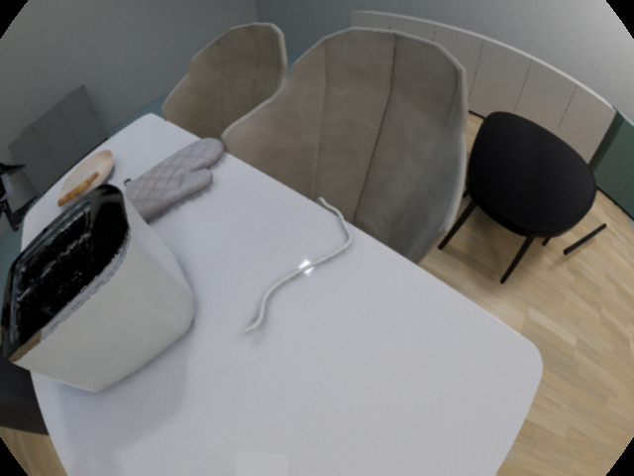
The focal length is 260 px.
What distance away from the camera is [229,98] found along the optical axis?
0.797 m

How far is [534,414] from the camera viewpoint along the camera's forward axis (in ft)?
2.223

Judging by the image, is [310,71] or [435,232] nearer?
[435,232]

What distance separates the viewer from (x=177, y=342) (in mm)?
310

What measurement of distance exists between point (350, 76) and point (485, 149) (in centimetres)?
90.3

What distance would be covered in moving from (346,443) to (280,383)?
0.110 meters

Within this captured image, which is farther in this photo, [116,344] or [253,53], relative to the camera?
[253,53]

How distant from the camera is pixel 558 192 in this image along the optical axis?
0.847 meters

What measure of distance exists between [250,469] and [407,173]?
60.7 centimetres

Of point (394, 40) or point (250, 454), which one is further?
point (394, 40)

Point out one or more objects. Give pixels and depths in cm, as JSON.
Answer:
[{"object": "power cord", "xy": [264, 304], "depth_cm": 33.3}, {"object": "grey quilted oven mitt", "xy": [153, 191], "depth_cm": 45.3}]

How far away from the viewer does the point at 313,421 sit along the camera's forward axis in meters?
0.250

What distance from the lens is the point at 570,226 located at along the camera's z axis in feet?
2.392

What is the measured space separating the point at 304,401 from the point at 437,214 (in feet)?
1.245

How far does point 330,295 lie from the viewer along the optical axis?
34.9 centimetres

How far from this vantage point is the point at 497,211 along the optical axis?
0.788m

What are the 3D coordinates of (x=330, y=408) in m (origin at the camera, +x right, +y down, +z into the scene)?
(0.016, 0.201, 0.260)

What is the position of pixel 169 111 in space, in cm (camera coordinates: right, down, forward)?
(-51.4, -44.1, 72.3)
